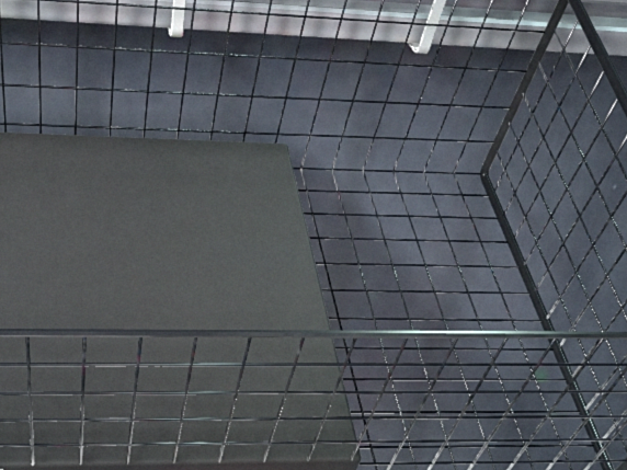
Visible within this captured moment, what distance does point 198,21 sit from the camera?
338mm

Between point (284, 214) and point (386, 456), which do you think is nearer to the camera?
point (284, 214)

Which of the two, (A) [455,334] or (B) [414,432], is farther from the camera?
(B) [414,432]

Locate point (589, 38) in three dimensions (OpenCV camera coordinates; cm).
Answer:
(8.8, -6.3, 32.8)

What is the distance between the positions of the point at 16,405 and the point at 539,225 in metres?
0.27

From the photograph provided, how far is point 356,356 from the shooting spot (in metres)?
0.47

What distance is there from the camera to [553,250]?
462 mm

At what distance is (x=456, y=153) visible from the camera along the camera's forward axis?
0.42 m

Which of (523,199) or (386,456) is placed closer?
(523,199)

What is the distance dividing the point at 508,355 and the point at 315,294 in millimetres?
201

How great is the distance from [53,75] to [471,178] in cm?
18.2

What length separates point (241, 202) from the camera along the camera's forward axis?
347mm

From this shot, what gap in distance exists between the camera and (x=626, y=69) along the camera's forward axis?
16.48 inches

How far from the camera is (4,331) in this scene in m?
0.21

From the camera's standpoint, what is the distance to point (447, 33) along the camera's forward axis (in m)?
0.36

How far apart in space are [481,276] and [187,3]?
0.660 ft

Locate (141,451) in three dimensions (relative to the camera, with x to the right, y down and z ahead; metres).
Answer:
(-0.047, 0.059, 0.263)
